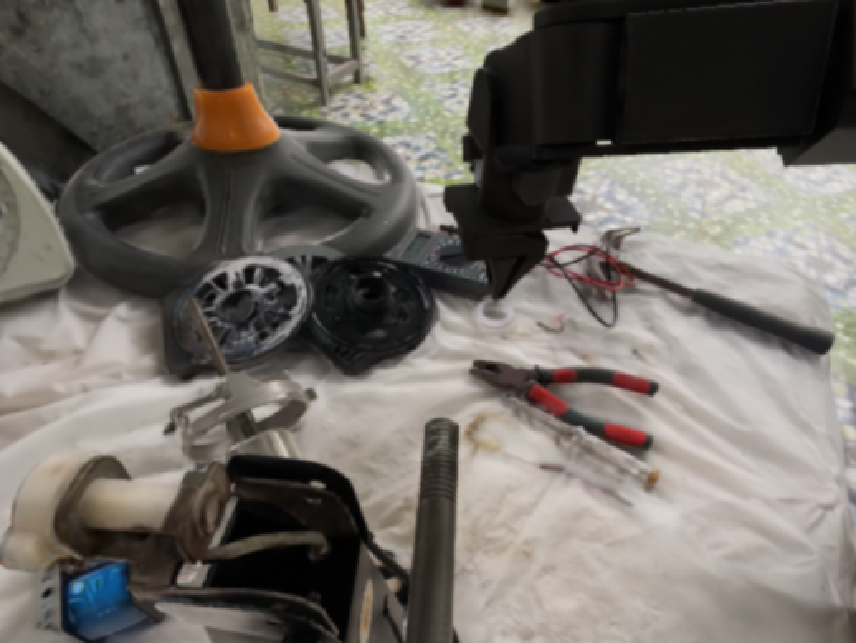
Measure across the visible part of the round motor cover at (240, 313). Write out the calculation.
True span ≈ 14.1 cm
Edges: (161, 321), (315, 306)
Span in the image = √((315 − 161)² + (321 − 306)²) = 155 px
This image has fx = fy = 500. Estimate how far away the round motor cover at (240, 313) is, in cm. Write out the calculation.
Depth = focal length × true span ÷ span in the image = 500 × 14.1 ÷ 155 = 45.5 cm
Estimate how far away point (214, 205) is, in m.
0.53
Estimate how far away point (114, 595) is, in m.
0.28
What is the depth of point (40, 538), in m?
0.15
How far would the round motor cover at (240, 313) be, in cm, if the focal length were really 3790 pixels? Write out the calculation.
Depth = focal length × true span ÷ span in the image = 3790 × 14.1 ÷ 155 = 344.8 cm
